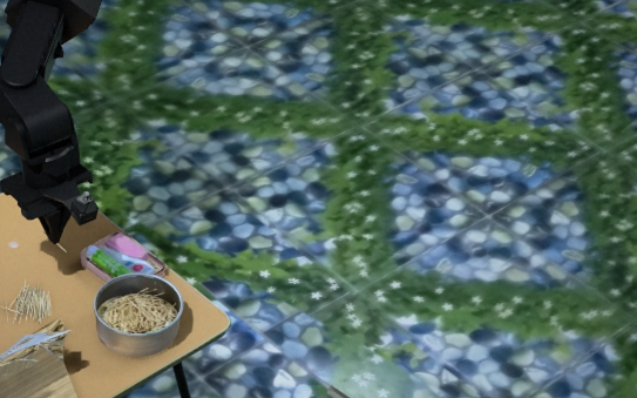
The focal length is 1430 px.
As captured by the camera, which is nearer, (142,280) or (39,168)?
(39,168)

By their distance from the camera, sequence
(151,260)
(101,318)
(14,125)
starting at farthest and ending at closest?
(151,260) > (101,318) > (14,125)

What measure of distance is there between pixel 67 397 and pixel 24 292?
20.3 centimetres

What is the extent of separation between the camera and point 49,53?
1812 millimetres

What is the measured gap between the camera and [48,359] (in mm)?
1821

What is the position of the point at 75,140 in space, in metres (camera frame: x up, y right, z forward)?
(0.073, -0.304, 1.790)

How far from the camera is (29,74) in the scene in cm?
176.8

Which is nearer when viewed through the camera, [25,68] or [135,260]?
[25,68]

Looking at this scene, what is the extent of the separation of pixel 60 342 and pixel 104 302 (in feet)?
0.42

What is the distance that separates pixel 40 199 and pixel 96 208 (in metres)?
0.08

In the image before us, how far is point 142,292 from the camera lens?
191.7cm

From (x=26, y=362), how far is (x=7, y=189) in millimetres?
236

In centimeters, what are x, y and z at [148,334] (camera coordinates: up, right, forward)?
(-17.1, -21.6, 181.2)

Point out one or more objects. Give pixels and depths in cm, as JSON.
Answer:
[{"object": "green glue stick", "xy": [110, 267], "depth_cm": 192.8}, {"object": "grey metal pot", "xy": [142, 282], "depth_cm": 190.6}]

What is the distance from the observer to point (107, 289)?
1.88m

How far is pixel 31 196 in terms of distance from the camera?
1787 mm

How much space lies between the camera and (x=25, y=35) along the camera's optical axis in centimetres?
180.7

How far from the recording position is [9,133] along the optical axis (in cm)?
176.2
